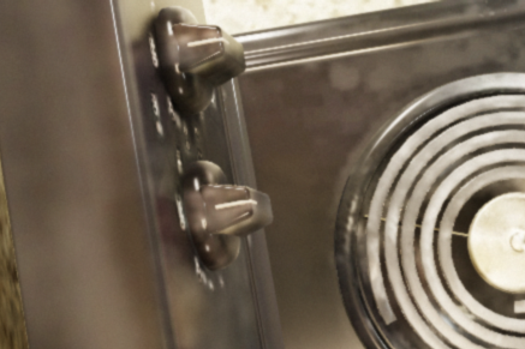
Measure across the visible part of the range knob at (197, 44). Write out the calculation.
True size ~ 3.3 cm
Edge pixels: (164, 76), (217, 25)
Size in pixels = sqrt((217 - 164)**2 + (76 - 25)**2) = 74 px
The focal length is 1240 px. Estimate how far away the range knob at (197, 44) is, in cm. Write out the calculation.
Distance from the camera = focal length * true size / size in pixels = 1240 * 3.3 / 74 = 55.3 cm
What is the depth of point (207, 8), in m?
0.86
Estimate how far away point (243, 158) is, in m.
0.79
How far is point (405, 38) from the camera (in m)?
0.80
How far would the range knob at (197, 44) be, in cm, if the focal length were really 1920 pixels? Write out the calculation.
Distance from the camera = focal length * true size / size in pixels = 1920 * 3.3 / 74 = 85.6 cm
